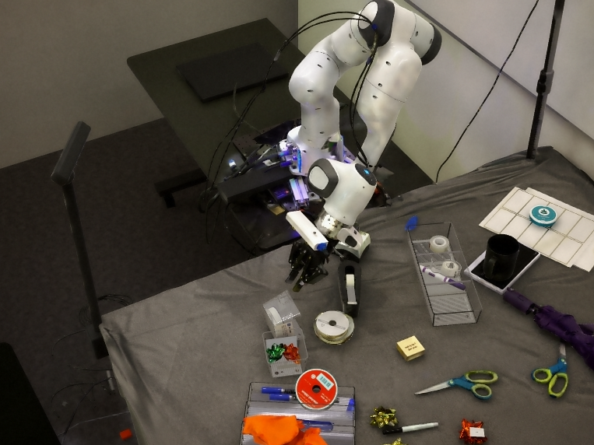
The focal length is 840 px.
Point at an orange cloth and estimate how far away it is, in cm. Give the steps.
Pixel: (308, 442)
Edge pixels: (244, 422), (325, 442)
Size in the image = sqrt((325 - 244)**2 + (442 - 422)**2) = 83 px
Real size ~ 18.2 cm
Depth = focal length * real size / size in the image = 840 * 18.2 / 83 = 184.2 cm
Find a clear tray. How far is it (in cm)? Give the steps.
Pixel: (441, 301)
Edge pixels: (418, 281), (467, 267)
Size in the image = sqrt((467 - 418)**2 + (281 - 267)**2) = 51 px
Real size ~ 13.5 cm
Depth = focal length * real size / size in the image = 840 * 13.5 / 51 = 222.4 cm
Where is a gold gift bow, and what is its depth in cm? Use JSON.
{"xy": [384, 418], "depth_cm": 194.3}
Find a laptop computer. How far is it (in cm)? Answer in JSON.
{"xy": [204, 71], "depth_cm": 303.8}
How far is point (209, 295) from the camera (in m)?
2.278
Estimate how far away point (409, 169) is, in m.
2.618
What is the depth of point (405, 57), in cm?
194.0
